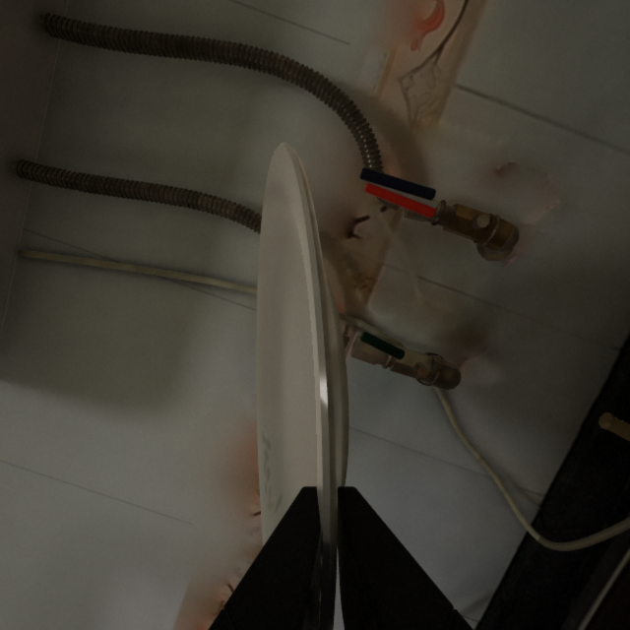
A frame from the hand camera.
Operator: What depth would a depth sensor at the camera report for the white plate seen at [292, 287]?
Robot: Approximately 16.6 cm.
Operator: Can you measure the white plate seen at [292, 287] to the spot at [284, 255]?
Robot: Approximately 1.9 cm.
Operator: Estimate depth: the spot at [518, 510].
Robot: Approximately 40.7 cm.
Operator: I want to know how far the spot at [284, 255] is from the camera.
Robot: Approximately 17.3 cm.
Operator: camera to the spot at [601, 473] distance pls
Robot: Approximately 39.9 cm.
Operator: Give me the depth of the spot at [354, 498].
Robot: Approximately 7.0 cm.
